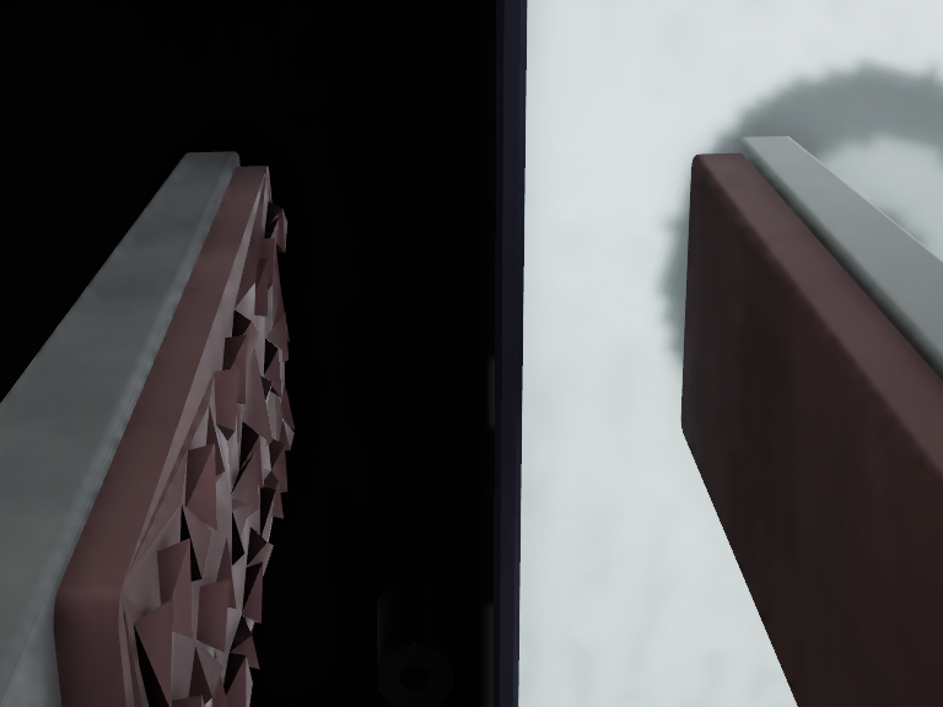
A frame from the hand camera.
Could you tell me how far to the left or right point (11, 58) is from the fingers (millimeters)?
left 34
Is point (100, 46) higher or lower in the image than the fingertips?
higher
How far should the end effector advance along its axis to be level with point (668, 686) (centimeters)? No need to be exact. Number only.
2
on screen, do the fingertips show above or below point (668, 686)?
above
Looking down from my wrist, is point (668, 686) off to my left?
no
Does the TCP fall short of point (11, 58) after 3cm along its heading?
no
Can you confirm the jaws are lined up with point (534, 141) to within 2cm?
yes
